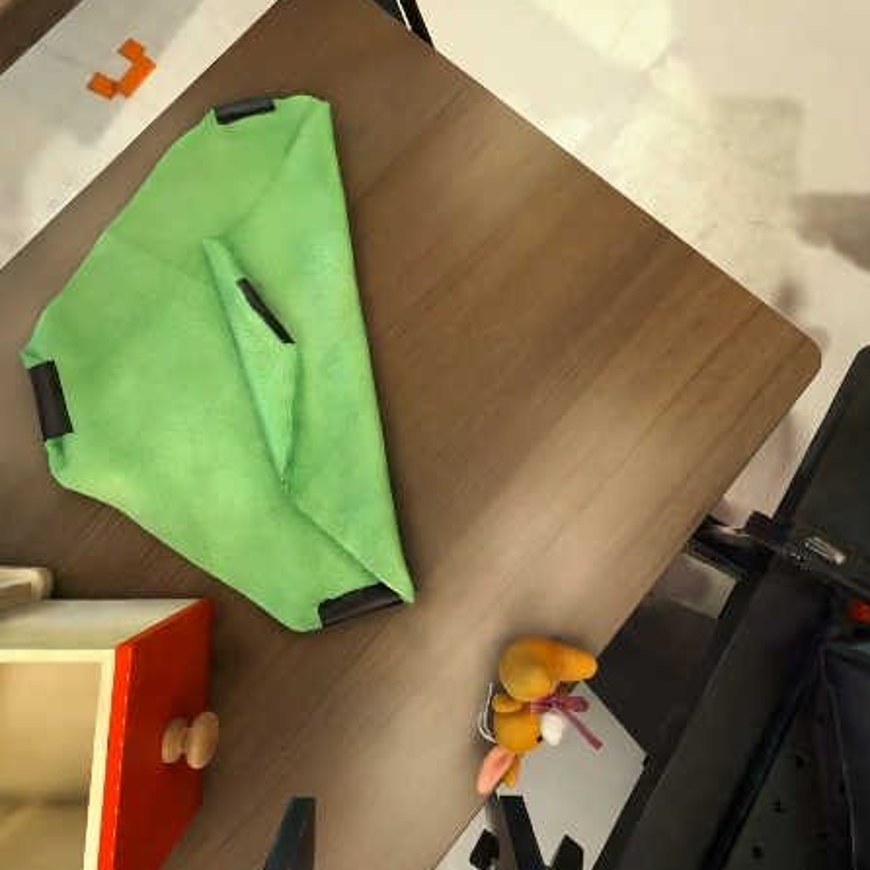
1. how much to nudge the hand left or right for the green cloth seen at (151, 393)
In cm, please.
Just about 16.6 centimetres left.
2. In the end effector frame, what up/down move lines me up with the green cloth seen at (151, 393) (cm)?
Looks like 16.7 centimetres up.
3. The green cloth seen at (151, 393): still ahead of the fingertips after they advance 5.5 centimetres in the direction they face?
yep
